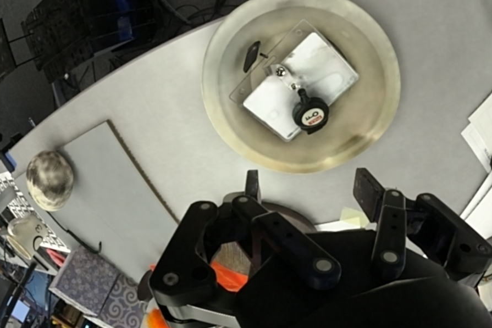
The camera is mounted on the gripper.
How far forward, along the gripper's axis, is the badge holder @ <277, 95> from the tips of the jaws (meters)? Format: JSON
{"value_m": 0.050}

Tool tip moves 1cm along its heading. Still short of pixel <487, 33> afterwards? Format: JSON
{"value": true}

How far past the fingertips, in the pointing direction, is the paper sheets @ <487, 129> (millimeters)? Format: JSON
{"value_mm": 43}

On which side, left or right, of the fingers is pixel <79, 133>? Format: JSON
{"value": "left"}

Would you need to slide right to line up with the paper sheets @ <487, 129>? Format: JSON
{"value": true}

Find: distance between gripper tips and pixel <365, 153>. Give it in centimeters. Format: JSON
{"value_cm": 10.9}

